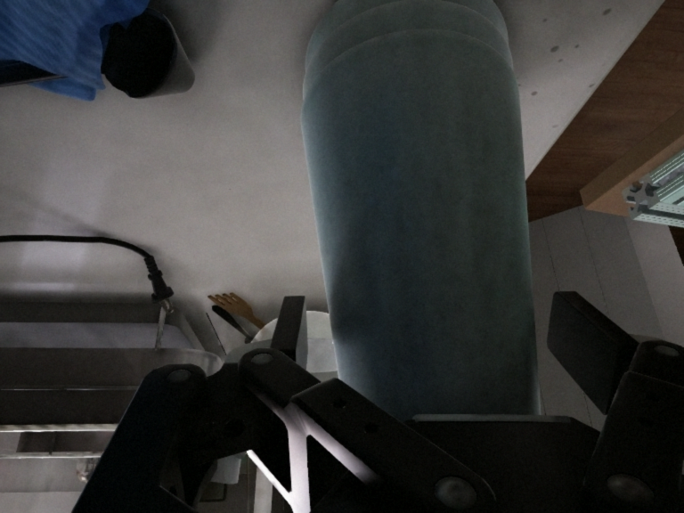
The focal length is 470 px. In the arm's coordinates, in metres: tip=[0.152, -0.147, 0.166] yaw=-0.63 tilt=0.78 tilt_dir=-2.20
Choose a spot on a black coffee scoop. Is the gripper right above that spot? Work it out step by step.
Black coffee scoop: pixel (153, 43)
Going straight down, the gripper lands at: (398, 82)
Error right in the picture: about -0.105 m
Error up in the picture: about 0.026 m
Picture right, in the arm's axes = (cos(yaw), sin(yaw)) = (cos(-0.63), sin(-0.63)) = (0.808, -0.589)
Picture up, in the arm's axes = (-sin(yaw), cos(yaw)) = (0.589, 0.808)
Move = error right * picture right + error up * picture up = -0.105 * (0.808, -0.589) + 0.026 * (0.589, 0.808) = (-0.070, 0.083) m
Goal = tip + move = (0.152, -0.147) + (-0.070, 0.083) = (0.082, -0.064) m
Distance to move = sqrt((-0.070)^2 + 0.083^2) = 0.109 m
Lined up (within 0.02 m)? 0.109 >= 0.02, so no
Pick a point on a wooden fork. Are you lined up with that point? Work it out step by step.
Wooden fork: pixel (234, 304)
Going straight down, the gripper lands at: (398, 82)
Error right in the picture: about -0.135 m
Error up in the picture: about -0.277 m
Picture right, in the arm's axes = (cos(yaw), sin(yaw)) = (cos(-0.63), sin(-0.63)) = (0.808, -0.589)
Picture up, in the arm's axes = (-sin(yaw), cos(yaw)) = (0.589, 0.808)
Move = error right * picture right + error up * picture up = -0.135 * (0.808, -0.589) + (-0.277) * (0.589, 0.808) = (-0.272, -0.144) m
Goal = tip + move = (0.152, -0.147) + (-0.272, -0.144) = (-0.120, -0.291) m
Distance to move = sqrt((-0.272)^2 + (-0.144)^2) = 0.308 m
Lined up (within 0.02 m)? 0.308 >= 0.02, so no
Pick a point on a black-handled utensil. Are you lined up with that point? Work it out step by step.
Black-handled utensil: pixel (228, 316)
Going straight down, the gripper lands at: (398, 82)
Error right in the picture: about -0.148 m
Error up in the picture: about -0.311 m
Picture right, in the arm's axes = (cos(yaw), sin(yaw)) = (cos(-0.63), sin(-0.63)) = (0.808, -0.589)
Picture up, in the arm's axes = (-sin(yaw), cos(yaw)) = (0.589, 0.808)
Move = error right * picture right + error up * picture up = -0.148 * (0.808, -0.589) + (-0.311) * (0.589, 0.808) = (-0.303, -0.164) m
Goal = tip + move = (0.152, -0.147) + (-0.303, -0.164) = (-0.151, -0.311) m
Distance to move = sqrt((-0.303)^2 + (-0.164)^2) = 0.345 m
Lined up (within 0.02 m)? 0.345 >= 0.02, so no
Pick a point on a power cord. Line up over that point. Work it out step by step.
Power cord: pixel (155, 273)
Going straight down, the gripper lands at: (398, 82)
Error right in the picture: about -0.176 m
Error up in the picture: about -0.179 m
Picture right, in the arm's axes = (cos(yaw), sin(yaw)) = (cos(-0.63), sin(-0.63)) = (0.808, -0.589)
Picture up, in the arm's axes = (-sin(yaw), cos(yaw)) = (0.589, 0.808)
Move = error right * picture right + error up * picture up = -0.176 * (0.808, -0.589) + (-0.179) * (0.589, 0.808) = (-0.248, -0.041) m
Goal = tip + move = (0.152, -0.147) + (-0.248, -0.041) = (-0.096, -0.188) m
Distance to move = sqrt((-0.248)^2 + (-0.041)^2) = 0.251 m
Lined up to begin with (within 0.02 m)? 0.251 >= 0.02, so no
